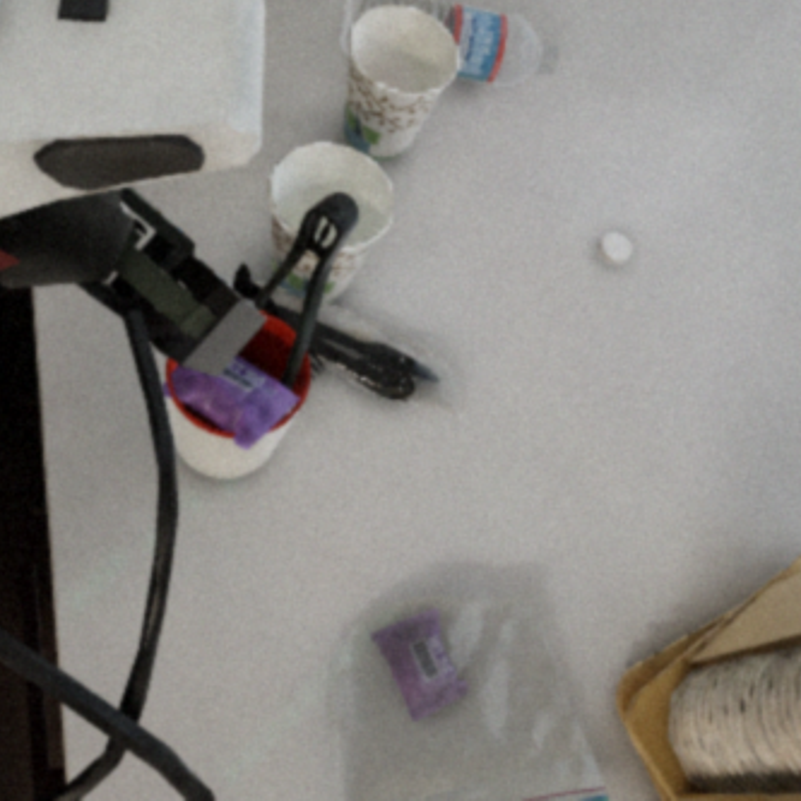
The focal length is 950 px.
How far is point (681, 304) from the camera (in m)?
0.83
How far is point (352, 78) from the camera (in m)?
0.74
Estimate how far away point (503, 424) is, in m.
0.74
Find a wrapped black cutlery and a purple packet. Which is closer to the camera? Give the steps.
Wrapped black cutlery: at (354, 359), depth ≈ 70.9 cm
Purple packet: at (222, 402), depth ≈ 56.8 cm
Comparison: 56.8 < 70.9
Answer: purple packet
